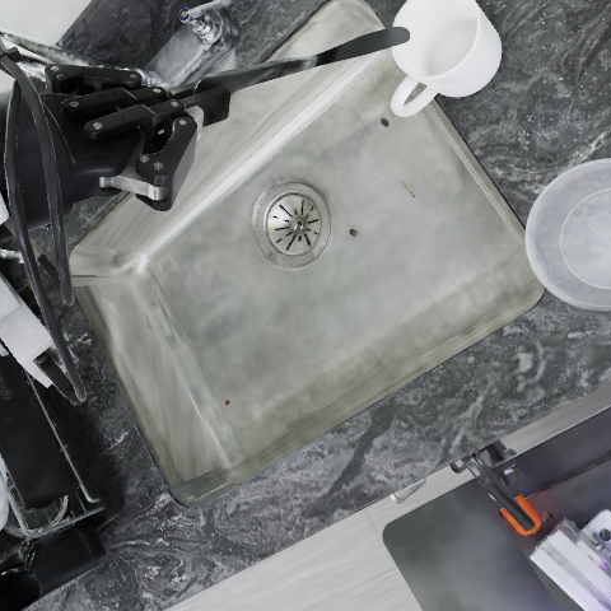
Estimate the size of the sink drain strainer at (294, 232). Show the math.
Actual span: about 8.4 cm
Edge pixels: (294, 193), (294, 255)
Span in the image = 255 - 193 = 62 px
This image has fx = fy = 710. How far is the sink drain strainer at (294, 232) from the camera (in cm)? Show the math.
Depth = focal length * actual span / span in the image = 710 * 8.4 / 62 = 96.2 cm
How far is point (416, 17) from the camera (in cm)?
63.5
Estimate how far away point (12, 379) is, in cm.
89.6
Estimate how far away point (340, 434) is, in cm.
76.1
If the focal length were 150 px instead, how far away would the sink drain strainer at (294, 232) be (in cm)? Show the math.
Depth = focal length * actual span / span in the image = 150 * 8.4 / 62 = 20.3 cm
